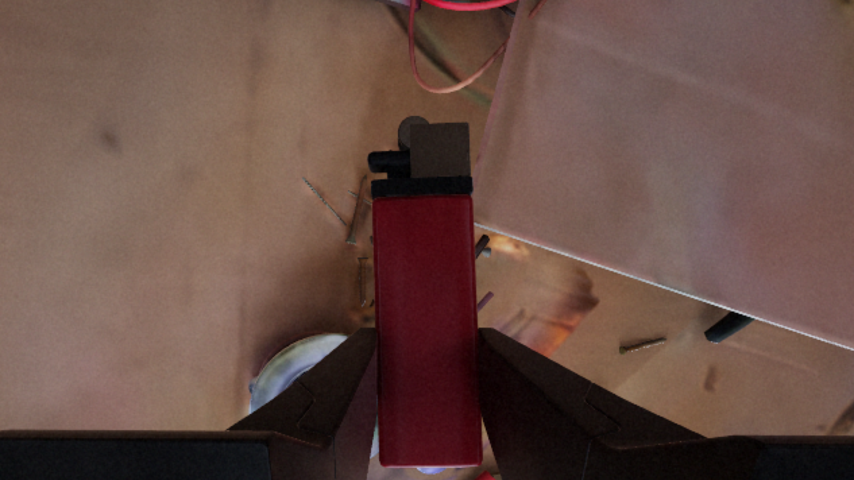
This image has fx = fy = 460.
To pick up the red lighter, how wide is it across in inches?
0.9 in

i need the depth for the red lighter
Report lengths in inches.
4.1 in

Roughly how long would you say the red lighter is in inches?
3.1 in

